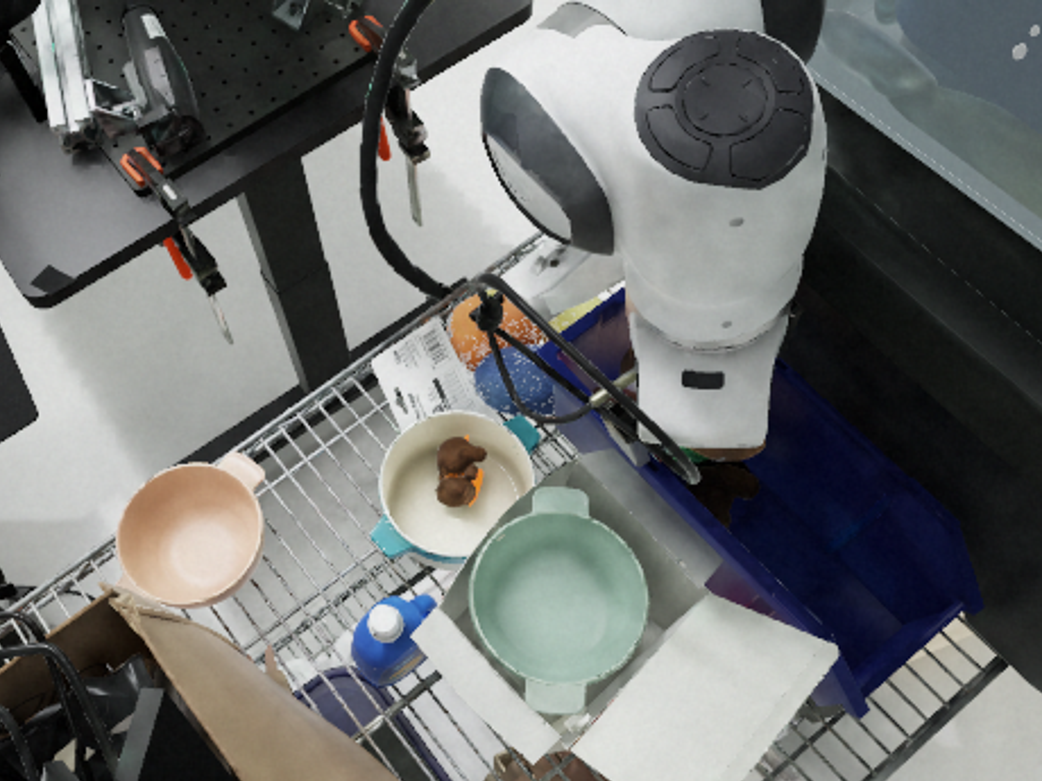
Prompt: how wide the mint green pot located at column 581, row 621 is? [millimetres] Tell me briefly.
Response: Something like 121 millimetres.

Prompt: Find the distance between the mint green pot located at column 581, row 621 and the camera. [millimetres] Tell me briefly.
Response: Maybe 671 millimetres.

